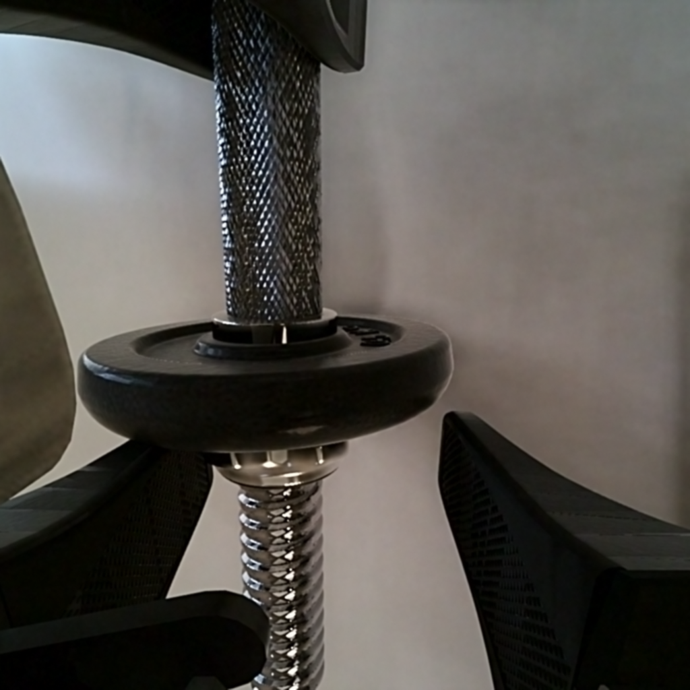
Say which is nearer to the lens: the black plate located at (199, 402) or the silver dumbbell bar located at (253, 116).
the black plate
Looking at this photo, what's the depth of point (195, 210)?
0.187 metres
Could you figure out which of point (408, 403) and point (484, 281) is farther away?
point (484, 281)
how far between the silver dumbbell bar located at (253, 116) and point (639, 75)
0.101 metres
